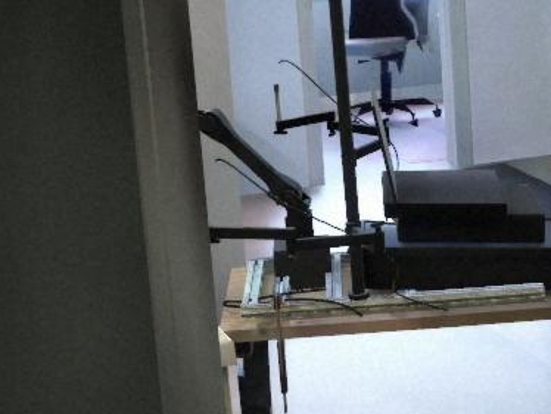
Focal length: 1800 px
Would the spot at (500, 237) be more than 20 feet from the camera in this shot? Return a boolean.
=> False
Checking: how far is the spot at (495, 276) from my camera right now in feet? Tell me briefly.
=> Depth: 13.7 feet.
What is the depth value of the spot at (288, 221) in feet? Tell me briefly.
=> It's roughly 14.6 feet from the lens.
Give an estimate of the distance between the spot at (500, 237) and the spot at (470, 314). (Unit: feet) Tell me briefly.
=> Somewhere around 0.7 feet.
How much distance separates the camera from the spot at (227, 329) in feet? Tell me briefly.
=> 13.5 feet.
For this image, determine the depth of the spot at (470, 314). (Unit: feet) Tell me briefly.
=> About 13.4 feet.
